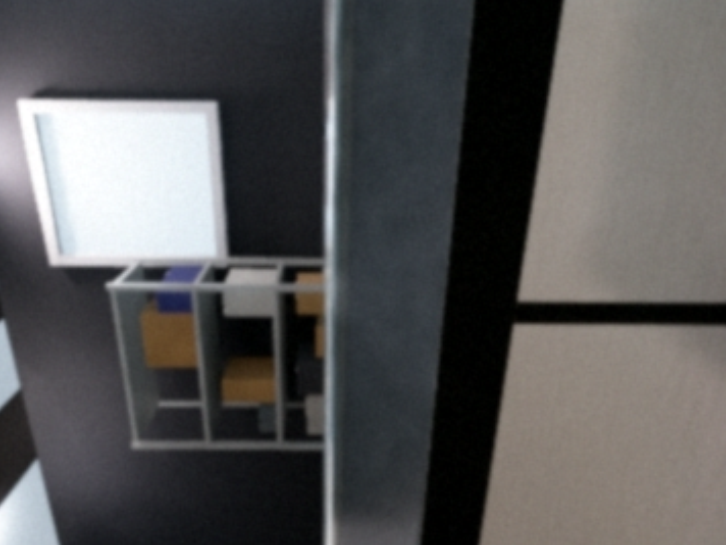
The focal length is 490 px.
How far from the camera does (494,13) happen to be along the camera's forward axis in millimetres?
139

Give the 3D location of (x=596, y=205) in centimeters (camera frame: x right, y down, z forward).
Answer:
(58.4, -17.2, 128.6)

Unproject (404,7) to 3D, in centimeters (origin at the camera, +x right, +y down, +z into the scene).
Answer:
(0.8, -5.0, 9.3)

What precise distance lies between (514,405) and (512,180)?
1799mm

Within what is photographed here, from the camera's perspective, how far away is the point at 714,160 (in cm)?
91.2

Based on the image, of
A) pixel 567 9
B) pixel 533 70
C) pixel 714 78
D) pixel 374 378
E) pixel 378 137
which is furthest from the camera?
pixel 567 9

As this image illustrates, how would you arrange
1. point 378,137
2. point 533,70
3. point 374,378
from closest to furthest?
point 378,137
point 374,378
point 533,70

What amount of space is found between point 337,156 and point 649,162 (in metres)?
1.173

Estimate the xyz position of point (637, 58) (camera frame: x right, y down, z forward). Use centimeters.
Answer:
(59.9, -47.2, 112.4)

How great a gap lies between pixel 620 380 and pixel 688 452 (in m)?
0.226

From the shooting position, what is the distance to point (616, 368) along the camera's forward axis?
1.201m

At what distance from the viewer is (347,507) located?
0.449 ft

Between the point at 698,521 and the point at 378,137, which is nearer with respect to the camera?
the point at 378,137

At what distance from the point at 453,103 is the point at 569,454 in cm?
152.7

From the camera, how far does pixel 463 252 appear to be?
16.3 centimetres

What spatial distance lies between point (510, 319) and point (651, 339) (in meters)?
1.067

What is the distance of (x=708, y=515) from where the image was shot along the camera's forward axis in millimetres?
930

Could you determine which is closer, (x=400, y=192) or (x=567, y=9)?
(x=400, y=192)

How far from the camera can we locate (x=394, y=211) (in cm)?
10.7

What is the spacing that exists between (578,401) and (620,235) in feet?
1.545

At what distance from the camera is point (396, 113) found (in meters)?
0.100

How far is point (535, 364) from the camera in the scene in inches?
64.70

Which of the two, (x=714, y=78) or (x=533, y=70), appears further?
(x=714, y=78)
